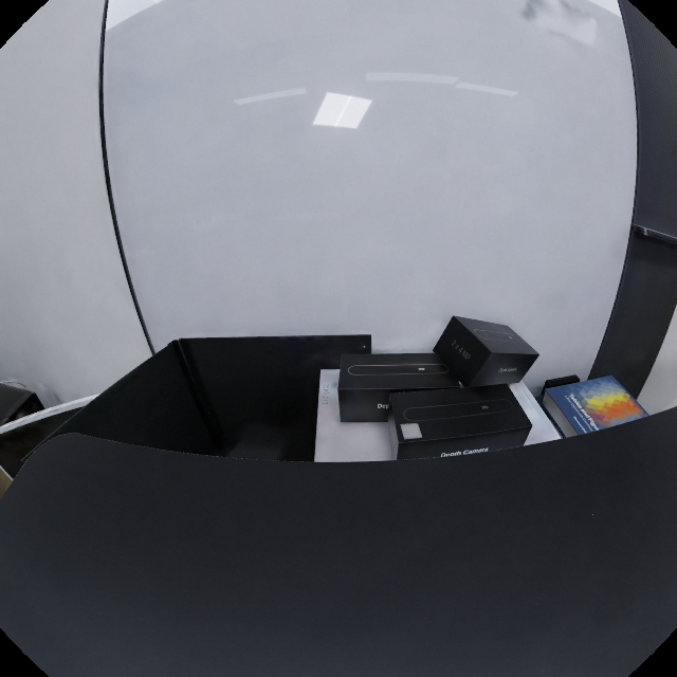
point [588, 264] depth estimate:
0.505 m
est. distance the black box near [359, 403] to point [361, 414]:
0.024 m
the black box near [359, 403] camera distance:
0.486 m
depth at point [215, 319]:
0.652 m
